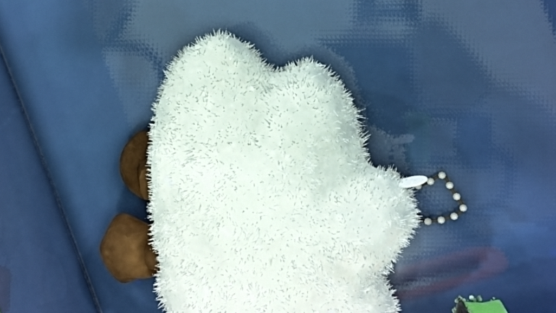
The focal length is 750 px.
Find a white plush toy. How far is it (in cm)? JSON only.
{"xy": [285, 165], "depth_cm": 19.1}
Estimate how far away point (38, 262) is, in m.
0.23
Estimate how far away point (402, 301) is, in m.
0.23
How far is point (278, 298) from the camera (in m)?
0.19
